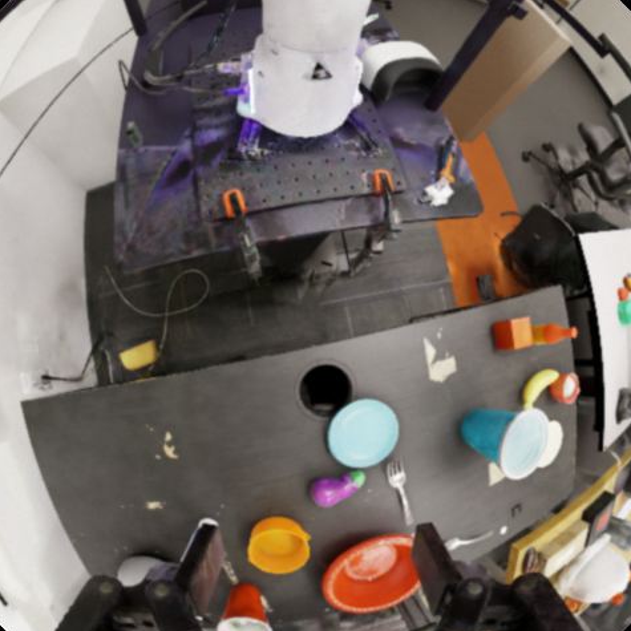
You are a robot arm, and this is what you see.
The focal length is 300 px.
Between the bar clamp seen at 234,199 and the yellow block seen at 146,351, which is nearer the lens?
The bar clamp, I think.
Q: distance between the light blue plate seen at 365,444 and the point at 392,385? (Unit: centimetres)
Somewhere around 9.1 centimetres.
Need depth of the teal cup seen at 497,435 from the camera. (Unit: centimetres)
32.7 centimetres from the camera.
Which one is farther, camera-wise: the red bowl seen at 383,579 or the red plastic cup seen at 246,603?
The red bowl is further.
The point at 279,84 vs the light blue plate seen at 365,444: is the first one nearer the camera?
Yep.
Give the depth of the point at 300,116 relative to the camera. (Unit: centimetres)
33.1 centimetres from the camera.
